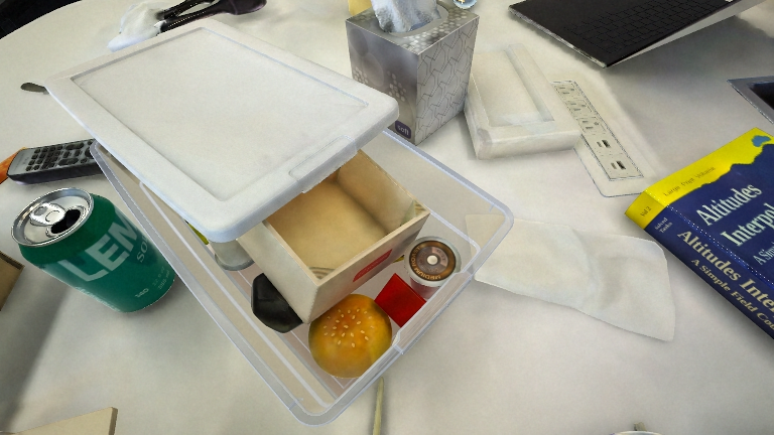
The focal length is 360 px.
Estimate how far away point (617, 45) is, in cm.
57.2
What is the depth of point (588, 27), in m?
0.608
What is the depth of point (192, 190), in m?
0.260
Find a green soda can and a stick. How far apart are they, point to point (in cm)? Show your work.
Green soda can: at (125, 274), depth ≈ 30.1 cm
Stick: at (380, 387), depth ≈ 29.6 cm
Gap in the image plane ≈ 23.5 cm
Depth gap = 30.1 − 29.6 = 0.5 cm
Total distance = √(gap in the image plane² + depth gap²) = √(23.5² + 0.5²) = 23.5 cm
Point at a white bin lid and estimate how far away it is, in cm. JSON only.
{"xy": [195, 132], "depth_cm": 31.0}
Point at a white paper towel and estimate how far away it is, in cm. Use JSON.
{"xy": [606, 278], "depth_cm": 34.9}
